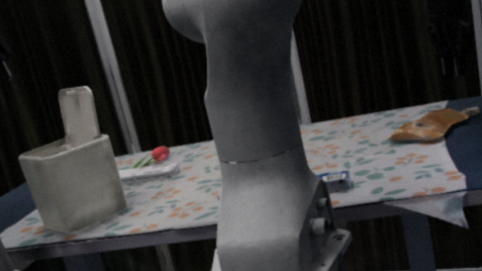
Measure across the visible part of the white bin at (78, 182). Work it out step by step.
True span ~ 17.0 cm
Edges: (25, 177), (111, 145)
Apparent span = sqrt((111 - 25)**2 + (177 - 145)**2) = 92 px
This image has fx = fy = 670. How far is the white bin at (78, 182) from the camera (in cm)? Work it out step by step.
Depth = focal length * true span / apparent span = 670 * 17.0 / 92 = 123.8 cm
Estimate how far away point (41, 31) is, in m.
2.003
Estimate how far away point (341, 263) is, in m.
0.817
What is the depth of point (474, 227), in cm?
202.0
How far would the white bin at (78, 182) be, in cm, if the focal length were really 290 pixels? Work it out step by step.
Depth = focal length * true span / apparent span = 290 * 17.0 / 92 = 53.6 cm
